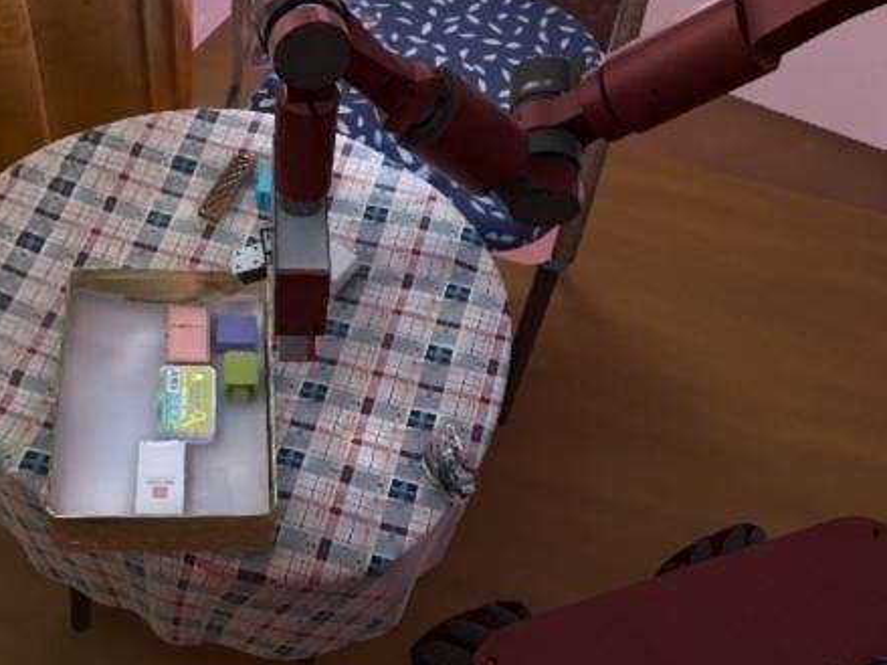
Operator: Depth estimate for the brown slatted bar @ (213, 199), please. Answer in cm.
Robot: Around 120.2 centimeters.
Operator: distance from camera to the purple block @ (239, 334) (cm)?
Robot: Around 108.0 centimeters.
Operator: Estimate the actual length of the sequined hair clip @ (451, 476). Answer in cm.
Robot: Around 6.8 centimeters.
